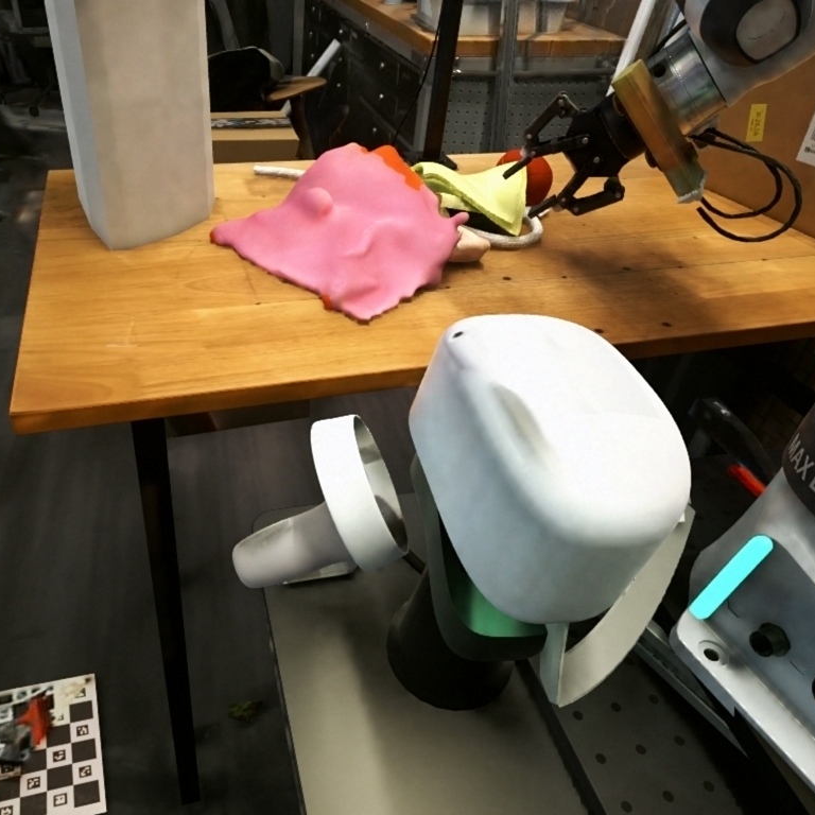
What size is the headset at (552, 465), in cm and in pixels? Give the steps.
Actual size ≈ 17.5 cm
Edge pixels: (471, 660), (605, 340)
Size in pixels = √((605 − 471)² + (660 − 340)²) = 347 px
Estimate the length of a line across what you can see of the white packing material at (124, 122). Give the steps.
Actual size ≈ 16.6 cm
Edge pixels: (67, 126), (210, 118)
Size in pixels = √((210 − 67)² + (126 − 118)²) = 143 px
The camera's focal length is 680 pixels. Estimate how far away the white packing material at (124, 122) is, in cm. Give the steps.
Depth = focal length × actual size / size in pixels = 680 × 16.6 / 143 = 78.9 cm
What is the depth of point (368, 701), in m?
0.421
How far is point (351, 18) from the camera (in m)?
2.270
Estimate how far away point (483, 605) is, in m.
0.346
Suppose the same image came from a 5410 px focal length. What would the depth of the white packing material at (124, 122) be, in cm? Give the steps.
Depth = focal length × actual size / size in pixels = 5410 × 16.6 / 143 = 628.0 cm
